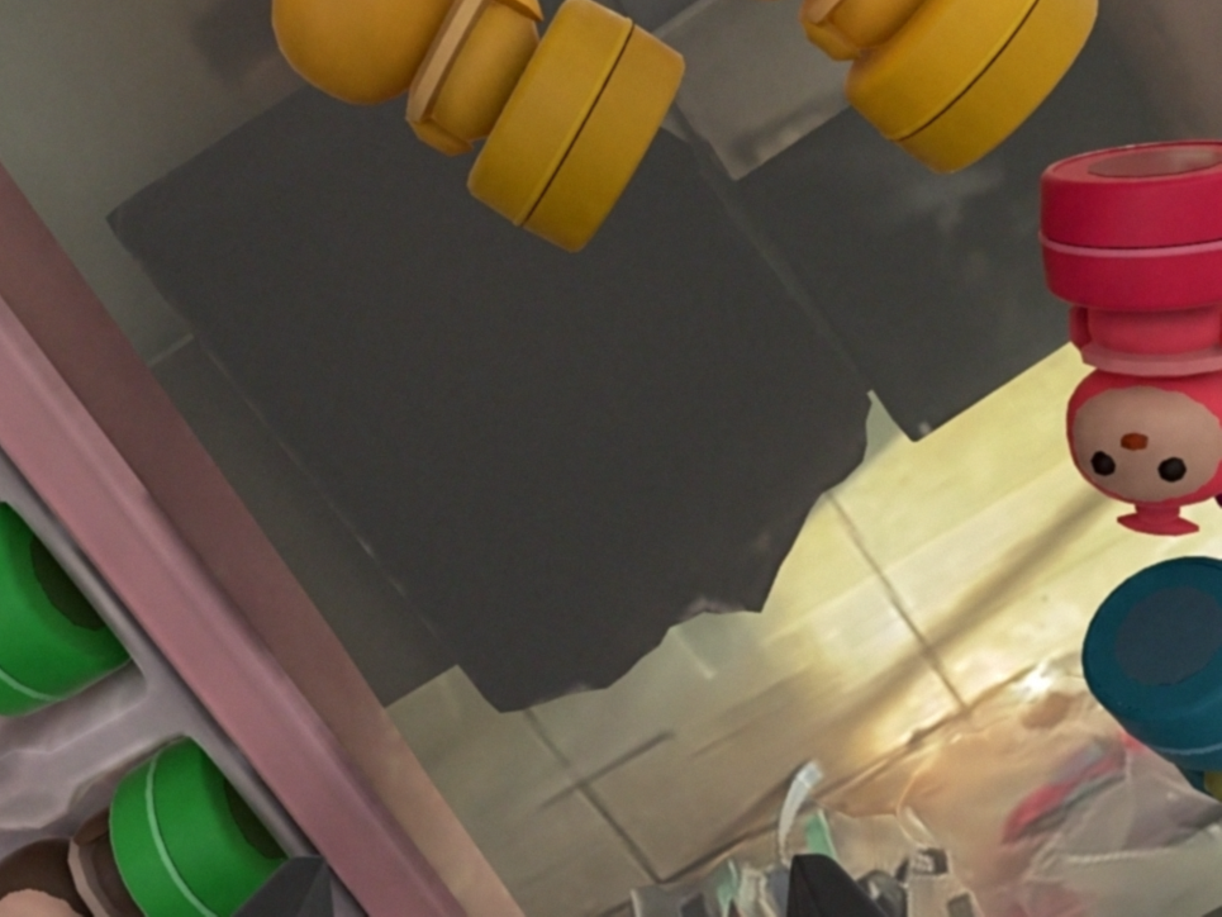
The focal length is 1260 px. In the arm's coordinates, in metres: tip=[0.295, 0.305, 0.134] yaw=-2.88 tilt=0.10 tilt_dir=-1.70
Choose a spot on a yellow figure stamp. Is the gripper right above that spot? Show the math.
Yellow figure stamp: at (386, 28)
Where the gripper would land: (546, 607)
Offset right in the image ≈ -0.014 m
Offset up in the image ≈ 0.069 m
Image right, in the arm's axes = (cos(yaw), sin(yaw)) = (cos(-2.88), sin(-2.88)) = (-0.966, -0.259)
Image up, in the arm's axes = (-sin(yaw), cos(yaw)) = (0.259, -0.966)
Move = offset right · image right + offset up · image up = -0.014 · (-0.966, -0.259) + 0.069 · (0.259, -0.966) = (0.031, -0.063) m
New position = tip + move = (0.295, 0.305) + (0.031, -0.063) = (0.326, 0.242) m
Distance to move = √(0.031² + (-0.063)²) = 0.070 m
Lined up (within 0.02 m)? 0.070 ≥ 0.02, so no
